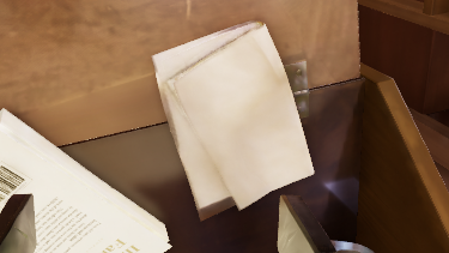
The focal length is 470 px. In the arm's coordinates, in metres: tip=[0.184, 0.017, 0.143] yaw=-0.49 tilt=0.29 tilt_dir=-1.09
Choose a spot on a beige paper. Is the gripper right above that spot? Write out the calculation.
Beige paper: at (218, 138)
Going straight down, the gripper lands at: (90, 35)
Error right in the image: about 0.113 m
Error up in the image: about -0.104 m
Image right, in the arm's axes = (cos(yaw), sin(yaw)) = (cos(-0.49), sin(-0.49)) = (0.882, -0.471)
Image up, in the arm's axes = (-sin(yaw), cos(yaw)) = (0.471, 0.882)
Move = error right * image right + error up * image up = 0.113 * (0.882, -0.471) + (-0.104) * (0.471, 0.882) = (0.051, -0.145) m
Target = tip + move = (0.184, 0.017) + (0.051, -0.145) = (0.235, -0.128) m
Length of the move = sqrt(0.051^2 + (-0.145)^2) = 0.154 m
Lined up (within 0.02 m)? 0.154 >= 0.02, so no
